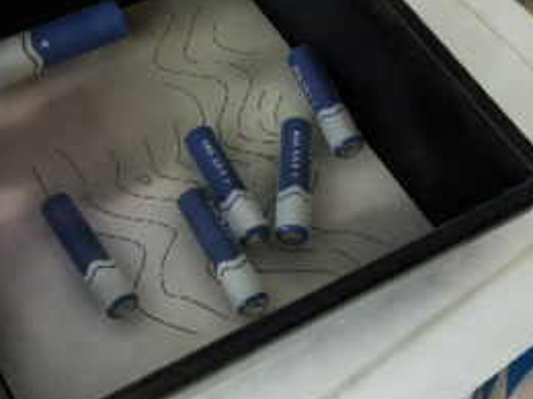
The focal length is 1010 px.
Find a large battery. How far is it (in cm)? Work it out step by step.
Pixel: (46, 43)
Edges: (44, 24), (59, 63)
Apparent size = √((59 - 44)² + (63 - 24)²) = 42 px
Real size ≈ 1.3 cm
Depth = focal length × real size / apparent size = 1010 × 1.3 / 42 = 31.3 cm
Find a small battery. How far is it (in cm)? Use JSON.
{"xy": [214, 168], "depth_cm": 31.0}
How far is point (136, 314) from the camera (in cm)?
29.4
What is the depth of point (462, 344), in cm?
31.2
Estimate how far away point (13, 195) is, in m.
0.313
